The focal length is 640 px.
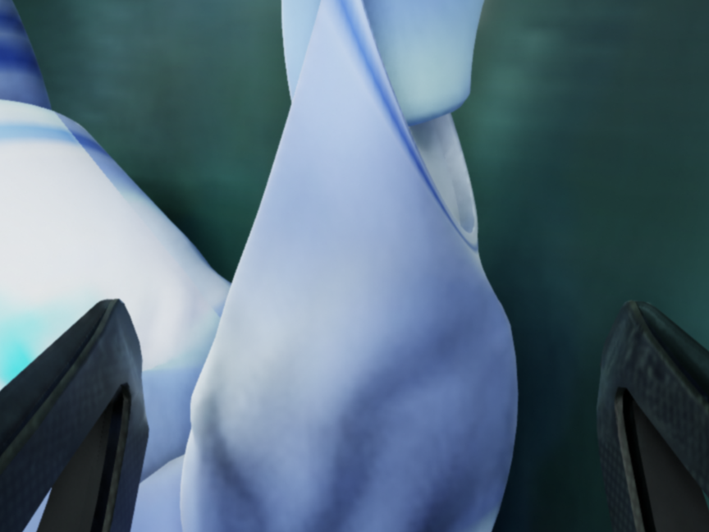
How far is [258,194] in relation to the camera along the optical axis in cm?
18.8

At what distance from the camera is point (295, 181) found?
0.092 m

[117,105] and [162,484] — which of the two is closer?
[162,484]

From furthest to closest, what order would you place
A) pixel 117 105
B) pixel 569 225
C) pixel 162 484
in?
pixel 117 105 → pixel 569 225 → pixel 162 484

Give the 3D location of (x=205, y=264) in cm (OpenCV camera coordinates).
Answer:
(-3.8, 0.0, 16.3)

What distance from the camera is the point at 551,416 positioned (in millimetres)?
151

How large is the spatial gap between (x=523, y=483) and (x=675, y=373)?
3.37 inches

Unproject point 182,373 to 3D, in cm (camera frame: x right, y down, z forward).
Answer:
(-3.8, 2.4, 14.3)

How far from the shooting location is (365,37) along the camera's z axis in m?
0.081

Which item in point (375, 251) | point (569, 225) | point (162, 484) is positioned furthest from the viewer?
point (569, 225)

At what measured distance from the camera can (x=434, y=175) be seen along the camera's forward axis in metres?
0.122

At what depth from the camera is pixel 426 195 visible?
0.087 meters

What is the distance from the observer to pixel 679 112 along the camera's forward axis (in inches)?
5.46

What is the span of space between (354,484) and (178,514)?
43 mm

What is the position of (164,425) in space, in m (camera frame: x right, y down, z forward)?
(-0.041, 0.034, 0.137)

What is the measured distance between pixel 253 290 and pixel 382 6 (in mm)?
46

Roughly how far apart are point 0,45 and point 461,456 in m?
0.143

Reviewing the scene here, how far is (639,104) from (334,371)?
0.321 feet

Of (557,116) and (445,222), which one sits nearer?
(445,222)

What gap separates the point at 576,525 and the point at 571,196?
0.076 metres

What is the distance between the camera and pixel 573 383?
0.149 metres

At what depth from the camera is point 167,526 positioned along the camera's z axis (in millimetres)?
119

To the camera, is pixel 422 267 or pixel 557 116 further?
pixel 557 116
